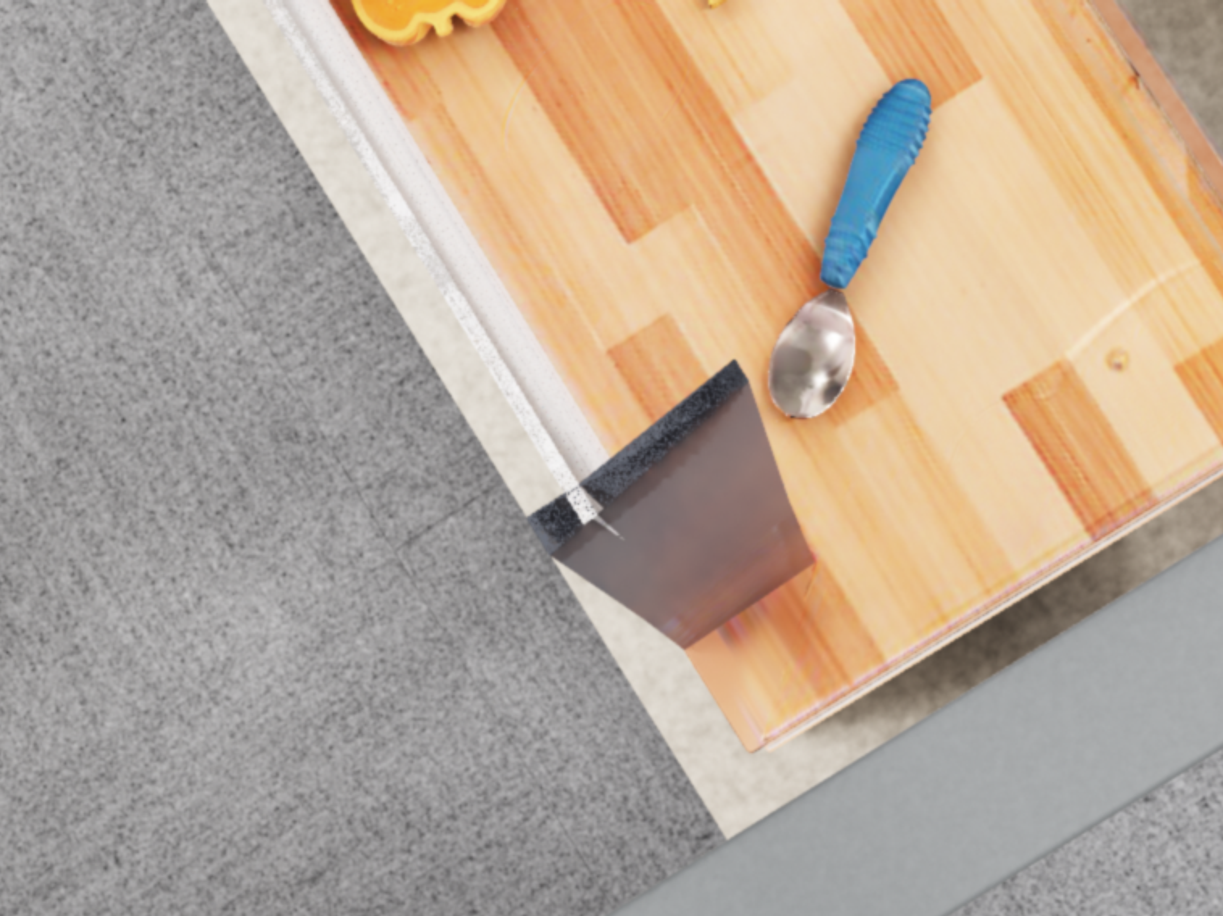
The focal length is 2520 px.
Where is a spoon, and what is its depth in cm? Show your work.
Pixel: (822, 326)
Endpoints: (789, 417), (923, 82)
Apparent span = sqrt((923 - 789)^2 + (417 - 82)^2) = 361 px
Physical span ≈ 14.0 cm
Distance = focal length * physical span / apparent span = 2520 * 14.0 / 361 = 97.7 cm
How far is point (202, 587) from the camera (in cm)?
156.2
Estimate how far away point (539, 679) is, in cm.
153.8
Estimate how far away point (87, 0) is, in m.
1.570
